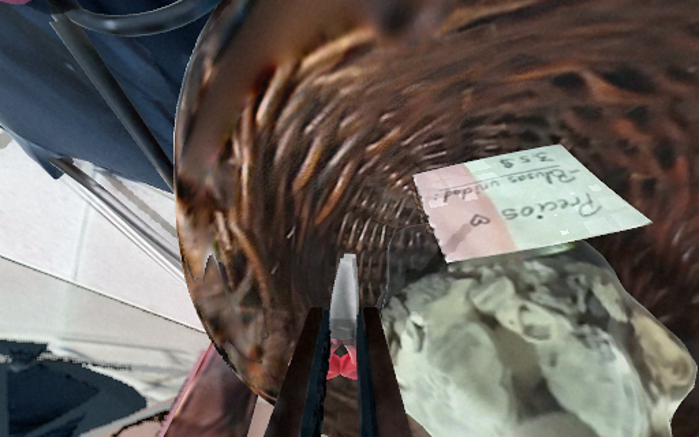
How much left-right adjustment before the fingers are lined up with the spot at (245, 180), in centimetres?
Just about 6.1 centimetres to the left.

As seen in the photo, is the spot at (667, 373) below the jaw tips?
Yes.

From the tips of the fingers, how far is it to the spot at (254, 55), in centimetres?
Around 12.4 centimetres, I'd say.

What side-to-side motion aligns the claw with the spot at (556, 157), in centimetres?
It comes to 14.2 centimetres to the right.

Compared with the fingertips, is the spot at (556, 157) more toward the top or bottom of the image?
The spot at (556, 157) is closer to the top edge than the fingertips.

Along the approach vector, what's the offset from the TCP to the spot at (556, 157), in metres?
Close to 0.076 metres.

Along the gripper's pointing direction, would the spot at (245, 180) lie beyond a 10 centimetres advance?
No.

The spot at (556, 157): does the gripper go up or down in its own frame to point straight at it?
You'd move up.

